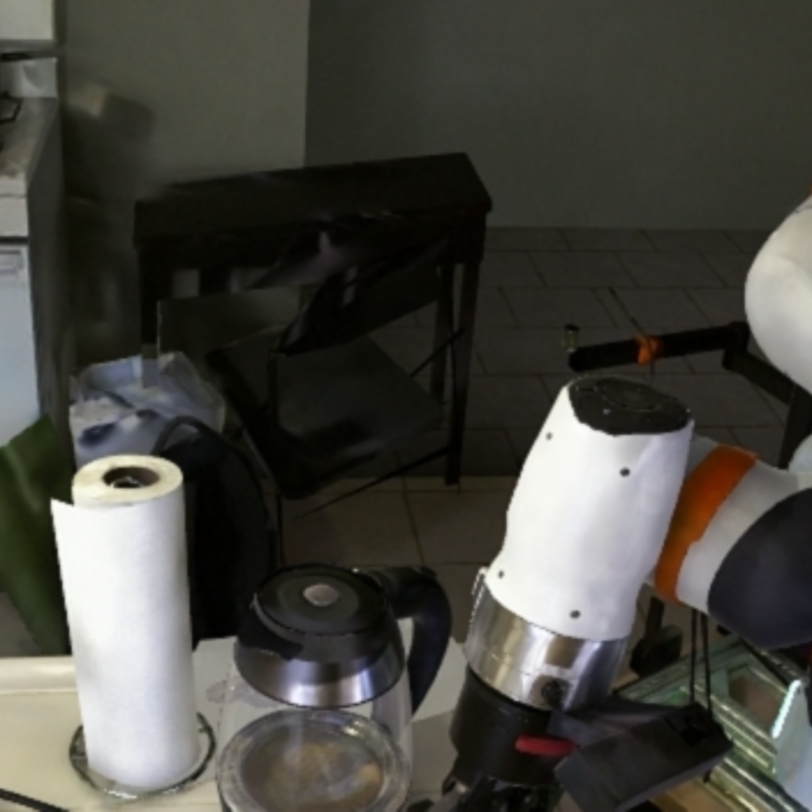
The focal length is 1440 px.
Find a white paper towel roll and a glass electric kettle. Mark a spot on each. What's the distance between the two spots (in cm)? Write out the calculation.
White paper towel roll: at (116, 625), depth ≈ 117.2 cm
Glass electric kettle: at (327, 739), depth ≈ 108.2 cm
Offset in the image plane ≈ 19.0 cm
Depth offset = 117.2 - 108.2 = 9.0 cm
Total distance = √(offset in the image plane² + depth offset²) = √(19.0² + 9.0²) = 21.0 cm
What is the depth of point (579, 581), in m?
0.778
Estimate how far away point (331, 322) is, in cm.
277.5
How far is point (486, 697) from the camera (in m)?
0.813
